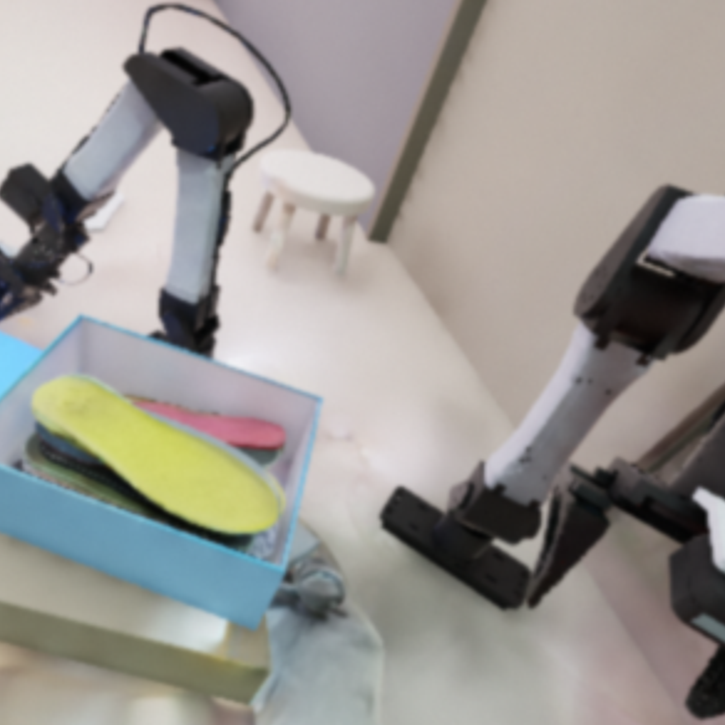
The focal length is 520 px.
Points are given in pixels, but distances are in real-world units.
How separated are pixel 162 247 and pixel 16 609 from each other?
845 millimetres

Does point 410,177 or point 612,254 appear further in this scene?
point 410,177

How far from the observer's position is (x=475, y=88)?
1167mm

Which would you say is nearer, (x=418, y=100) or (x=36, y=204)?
(x=36, y=204)

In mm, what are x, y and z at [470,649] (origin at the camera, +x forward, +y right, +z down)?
(639, 118, 341)

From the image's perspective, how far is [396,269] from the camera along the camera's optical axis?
4.456ft

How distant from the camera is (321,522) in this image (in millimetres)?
694

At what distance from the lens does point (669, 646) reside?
2.309ft

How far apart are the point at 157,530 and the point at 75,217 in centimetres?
49.1

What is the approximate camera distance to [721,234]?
430 millimetres

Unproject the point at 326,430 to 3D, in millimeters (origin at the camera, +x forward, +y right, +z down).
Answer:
(832, -67, 110)

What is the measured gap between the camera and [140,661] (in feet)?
1.449

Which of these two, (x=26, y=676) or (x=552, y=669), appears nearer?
(x=26, y=676)

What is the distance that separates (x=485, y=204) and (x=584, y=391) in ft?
2.127

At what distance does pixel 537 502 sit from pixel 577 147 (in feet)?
1.977

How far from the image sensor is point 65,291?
862mm

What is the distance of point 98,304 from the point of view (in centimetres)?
86.8

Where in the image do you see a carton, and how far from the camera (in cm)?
(182, 644), 42.2 cm
